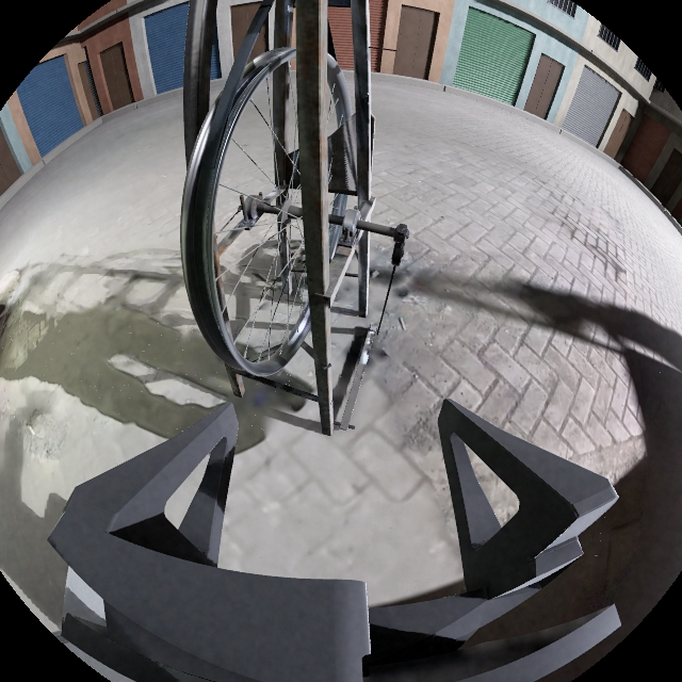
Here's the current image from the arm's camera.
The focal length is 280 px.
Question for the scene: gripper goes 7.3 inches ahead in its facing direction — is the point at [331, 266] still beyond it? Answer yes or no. Yes
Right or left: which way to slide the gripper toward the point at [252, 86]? Left
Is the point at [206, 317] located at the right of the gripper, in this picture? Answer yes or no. No
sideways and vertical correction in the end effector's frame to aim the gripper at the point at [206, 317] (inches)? Left by 6.0 inches / down by 1.7 inches
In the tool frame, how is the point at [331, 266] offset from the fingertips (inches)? Left by 0.2 inches / down by 1.3 inches / forward by 14.1 inches
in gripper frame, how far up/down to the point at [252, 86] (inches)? Up by 8.2 inches
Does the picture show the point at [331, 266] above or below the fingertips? Above
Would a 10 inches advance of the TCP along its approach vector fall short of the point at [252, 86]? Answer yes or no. No
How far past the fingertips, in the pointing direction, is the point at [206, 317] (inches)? 7.9 inches
